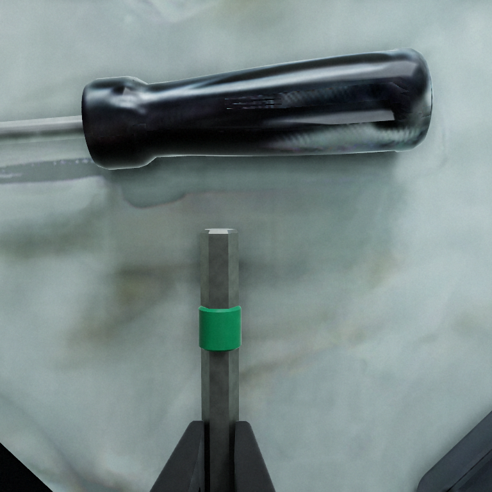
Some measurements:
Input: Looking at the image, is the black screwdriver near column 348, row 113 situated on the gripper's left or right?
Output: right
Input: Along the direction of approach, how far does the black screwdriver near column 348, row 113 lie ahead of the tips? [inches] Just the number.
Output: 1.5
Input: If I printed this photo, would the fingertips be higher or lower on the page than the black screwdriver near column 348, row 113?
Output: lower
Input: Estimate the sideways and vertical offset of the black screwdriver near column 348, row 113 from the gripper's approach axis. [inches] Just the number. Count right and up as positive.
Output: 1.2, 2.8
